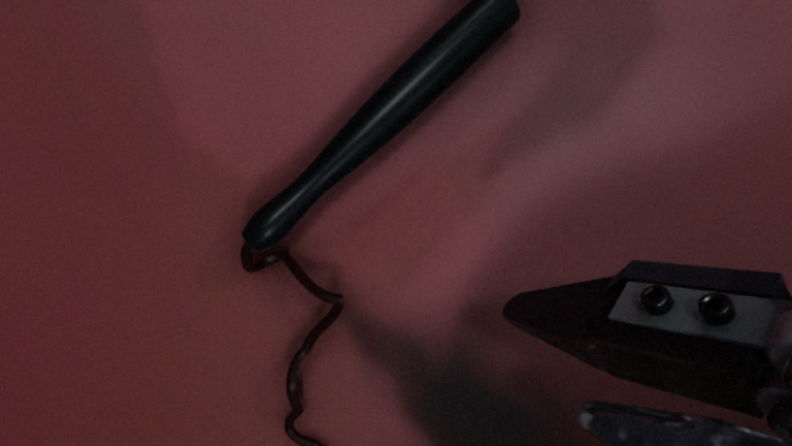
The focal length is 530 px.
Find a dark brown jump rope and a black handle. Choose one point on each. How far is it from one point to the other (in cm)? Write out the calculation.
Dark brown jump rope: pixel (323, 294), depth ≈ 22.5 cm
Black handle: pixel (417, 73), depth ≈ 20.7 cm
Offset in the image plane ≈ 9.7 cm
Depth offset = 22.5 - 20.7 = 1.8 cm
Straight-line distance = sqrt(offset in the image plane^2 + depth offset^2) = sqrt(9.7^2 + 1.8^2) = 9.9 cm
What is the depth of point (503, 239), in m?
0.249
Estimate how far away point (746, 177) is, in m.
0.258
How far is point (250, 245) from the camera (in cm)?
21.1
